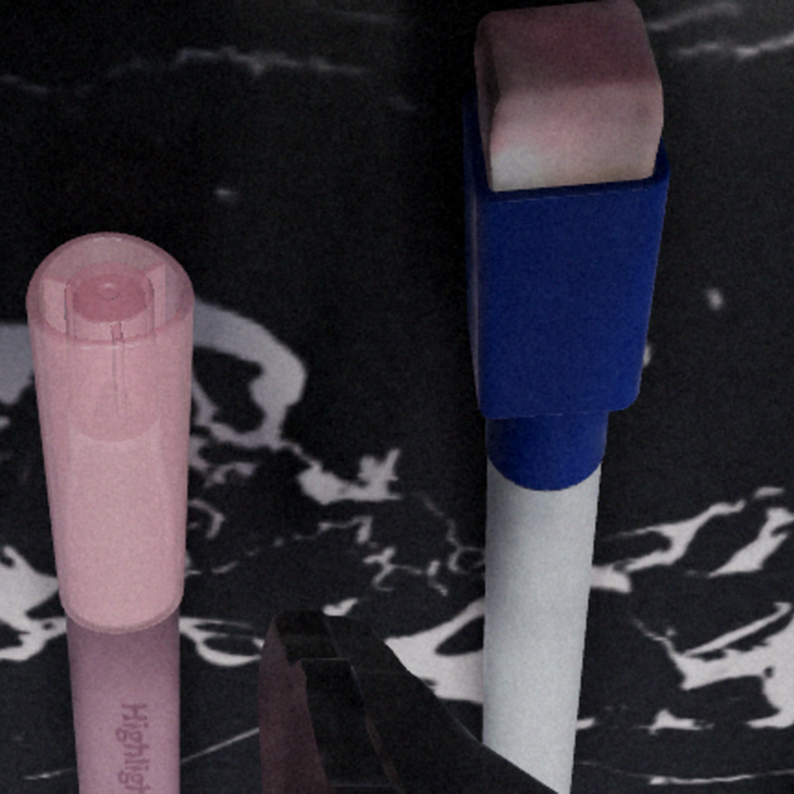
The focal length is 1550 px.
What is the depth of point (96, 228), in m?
0.122
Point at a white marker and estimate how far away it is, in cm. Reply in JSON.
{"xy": [521, 541], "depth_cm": 13.4}
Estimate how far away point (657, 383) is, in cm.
13.3
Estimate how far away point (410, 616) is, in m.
0.160
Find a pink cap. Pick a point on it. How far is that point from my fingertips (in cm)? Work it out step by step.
Where the fingertips would meet: at (114, 579), depth ≈ 14.0 cm
Pink cap: at (109, 511), depth ≈ 12.8 cm
Ahead = object depth - fingertip depth = 12.8 - 14.0 = -1.2 cm
Right of the fingertips ≈ 0.0 cm
Down from the fingertips ≈ -0.7 cm
Total distance = √(ahead² + right² + down²) = √((-1.2)² + 0.0² + (-0.7)²) = 1.4 cm
